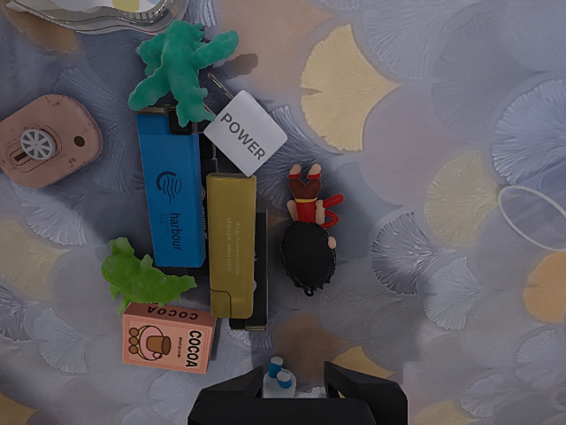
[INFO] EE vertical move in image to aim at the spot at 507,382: Down
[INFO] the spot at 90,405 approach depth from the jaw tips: 0.023 m
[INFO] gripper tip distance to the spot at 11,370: 0.199 m
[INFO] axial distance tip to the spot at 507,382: 0.019 m
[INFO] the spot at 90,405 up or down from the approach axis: Down
